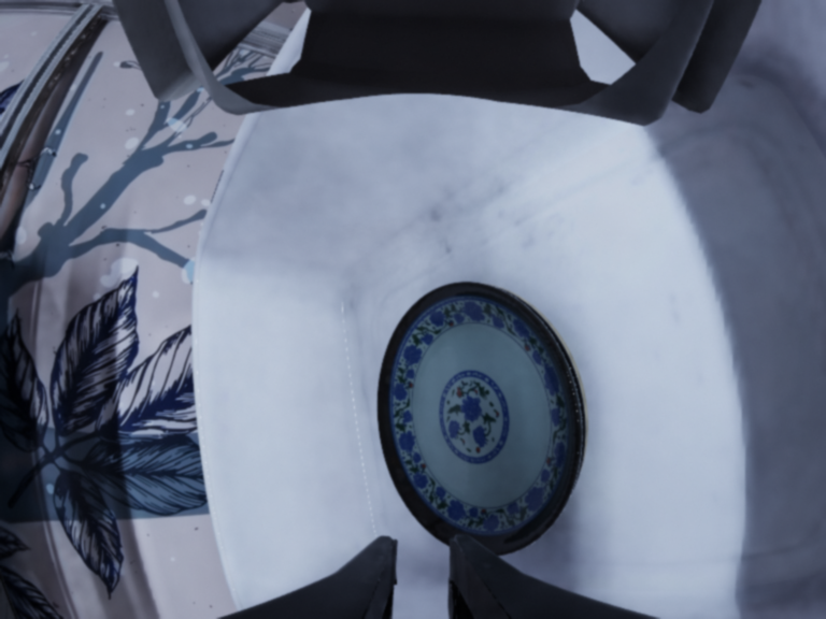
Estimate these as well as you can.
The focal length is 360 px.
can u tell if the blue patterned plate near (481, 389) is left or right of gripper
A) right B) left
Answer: A
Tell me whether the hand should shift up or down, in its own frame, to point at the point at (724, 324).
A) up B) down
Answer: A
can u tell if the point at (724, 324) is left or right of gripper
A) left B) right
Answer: B
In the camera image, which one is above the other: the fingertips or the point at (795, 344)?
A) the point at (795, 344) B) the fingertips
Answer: A
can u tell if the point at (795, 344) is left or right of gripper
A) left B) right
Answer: B
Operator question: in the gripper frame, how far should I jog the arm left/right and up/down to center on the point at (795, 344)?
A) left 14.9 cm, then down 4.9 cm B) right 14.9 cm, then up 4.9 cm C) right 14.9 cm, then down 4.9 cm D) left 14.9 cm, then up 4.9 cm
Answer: B
